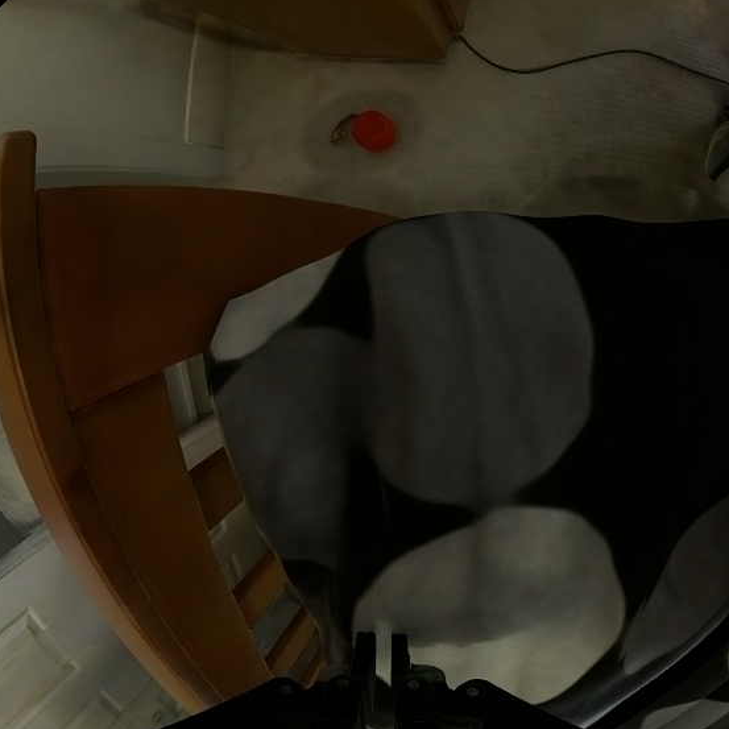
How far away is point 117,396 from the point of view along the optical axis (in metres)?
0.128

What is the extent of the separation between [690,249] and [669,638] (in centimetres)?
16.7

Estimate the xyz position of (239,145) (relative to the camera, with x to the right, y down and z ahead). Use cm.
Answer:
(-40.9, -70.5, 104.6)

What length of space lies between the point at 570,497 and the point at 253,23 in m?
1.050

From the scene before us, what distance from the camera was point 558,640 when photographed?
0.369ft

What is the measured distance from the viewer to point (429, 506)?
0.115 m

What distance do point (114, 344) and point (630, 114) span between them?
1.044m

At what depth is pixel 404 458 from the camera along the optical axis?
119mm

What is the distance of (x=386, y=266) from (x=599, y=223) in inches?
3.33

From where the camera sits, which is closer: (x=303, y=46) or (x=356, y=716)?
(x=356, y=716)

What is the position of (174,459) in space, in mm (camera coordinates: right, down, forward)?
(-88, 42, 157)

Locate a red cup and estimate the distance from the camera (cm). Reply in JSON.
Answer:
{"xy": [382, 133], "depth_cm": 80.5}

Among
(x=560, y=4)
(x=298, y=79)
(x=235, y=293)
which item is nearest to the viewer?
(x=235, y=293)

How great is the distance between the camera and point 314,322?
14.7cm

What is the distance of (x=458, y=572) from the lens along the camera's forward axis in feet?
0.372

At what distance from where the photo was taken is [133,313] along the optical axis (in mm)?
123

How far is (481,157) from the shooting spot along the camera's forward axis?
2.617ft

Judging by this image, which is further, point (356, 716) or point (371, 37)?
point (371, 37)
